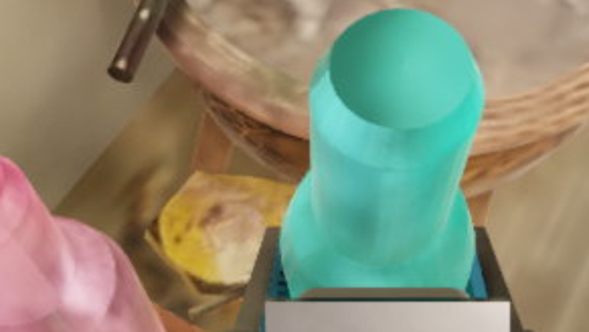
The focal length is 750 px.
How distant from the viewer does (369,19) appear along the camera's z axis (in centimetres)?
11.7

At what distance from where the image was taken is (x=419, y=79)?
4.31 inches

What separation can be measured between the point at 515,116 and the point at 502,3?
111 mm

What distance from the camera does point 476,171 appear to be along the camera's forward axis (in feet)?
2.054

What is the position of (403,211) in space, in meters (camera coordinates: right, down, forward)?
(0.018, 0.007, 0.122)

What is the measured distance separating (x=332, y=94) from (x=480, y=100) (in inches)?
0.89

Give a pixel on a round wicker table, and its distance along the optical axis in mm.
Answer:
(557,104), 558 mm

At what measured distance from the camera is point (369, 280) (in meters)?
0.144

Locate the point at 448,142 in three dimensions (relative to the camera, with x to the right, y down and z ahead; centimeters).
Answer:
(2.3, -0.3, 10.9)

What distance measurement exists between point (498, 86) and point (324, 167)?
18.69 inches

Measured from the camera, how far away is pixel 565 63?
577 millimetres

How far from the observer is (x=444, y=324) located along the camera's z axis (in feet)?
0.264

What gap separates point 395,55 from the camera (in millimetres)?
112

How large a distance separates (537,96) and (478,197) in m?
0.203

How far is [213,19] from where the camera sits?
0.602 metres
